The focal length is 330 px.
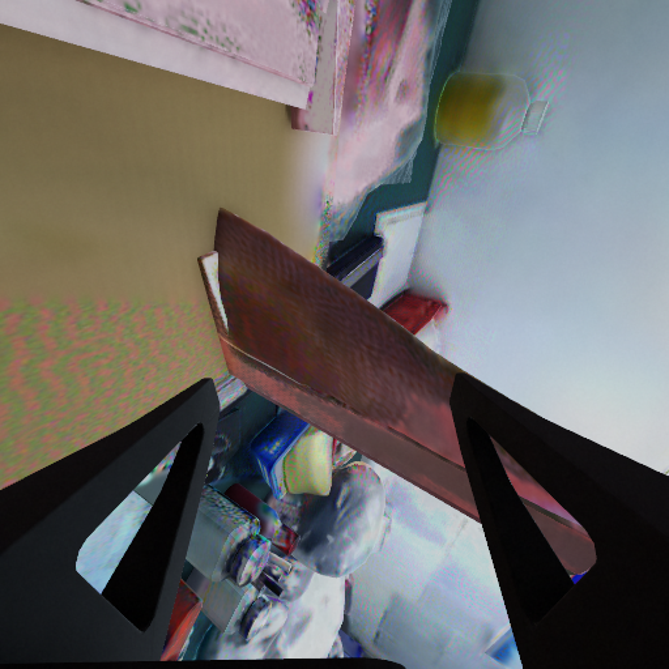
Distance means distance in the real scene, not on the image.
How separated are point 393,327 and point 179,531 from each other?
147mm

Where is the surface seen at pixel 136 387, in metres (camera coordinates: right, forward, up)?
(-0.129, 0.212, -0.034)

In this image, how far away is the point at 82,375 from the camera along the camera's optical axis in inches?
7.15

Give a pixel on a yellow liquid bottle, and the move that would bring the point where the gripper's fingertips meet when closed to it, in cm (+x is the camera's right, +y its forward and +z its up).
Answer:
[489, 110], offset (31.2, 54.5, 47.1)

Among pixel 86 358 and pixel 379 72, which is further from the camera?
pixel 379 72

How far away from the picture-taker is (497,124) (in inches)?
26.21

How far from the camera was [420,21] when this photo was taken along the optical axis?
39.4 cm

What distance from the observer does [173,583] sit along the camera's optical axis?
0.08 m

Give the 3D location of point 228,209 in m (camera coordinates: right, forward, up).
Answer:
(-0.075, 0.228, 0.087)

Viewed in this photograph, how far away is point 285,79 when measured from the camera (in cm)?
18.3

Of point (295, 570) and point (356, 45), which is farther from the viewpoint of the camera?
point (295, 570)

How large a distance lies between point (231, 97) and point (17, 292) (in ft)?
0.52

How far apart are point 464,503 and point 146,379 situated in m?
0.22

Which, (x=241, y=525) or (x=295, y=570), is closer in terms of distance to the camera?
(x=241, y=525)

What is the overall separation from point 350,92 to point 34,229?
351mm

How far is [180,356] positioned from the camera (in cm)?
23.5

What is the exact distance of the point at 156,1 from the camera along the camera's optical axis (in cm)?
11.7

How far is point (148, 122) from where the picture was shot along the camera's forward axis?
167 millimetres
